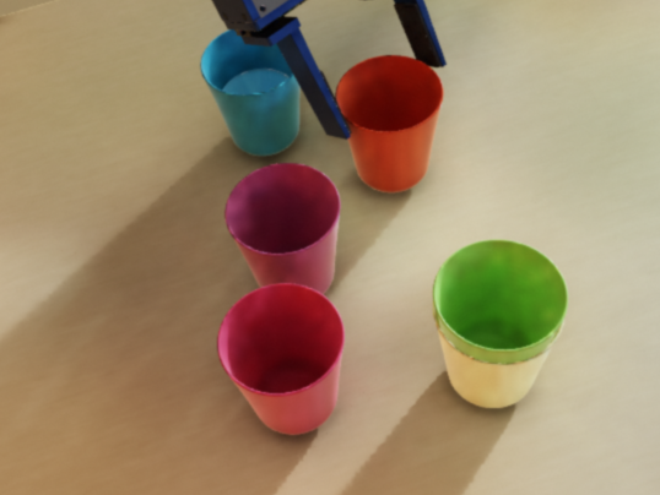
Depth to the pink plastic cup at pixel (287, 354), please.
63.4 centimetres
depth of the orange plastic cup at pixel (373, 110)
72.1 centimetres
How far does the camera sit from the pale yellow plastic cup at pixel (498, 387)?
57.2 centimetres
